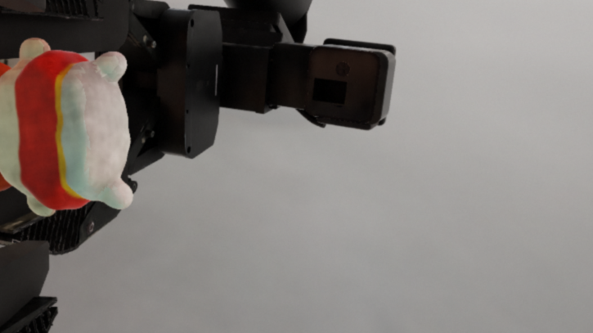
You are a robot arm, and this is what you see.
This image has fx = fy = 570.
[INFO] left/right shift for the surface at (149,41): 3 mm to the right
[INFO] range to the surface at (149,41): 277 mm
[INFO] fingertips to the surface at (209,111) along approach axis: 141 mm
[INFO] in-plane offset from the gripper axis to the surface at (209,111): 21 mm to the right / 9 mm up
[INFO] wrist-cam vertical offset from the tool axis to the surface at (149,41): 41 mm up
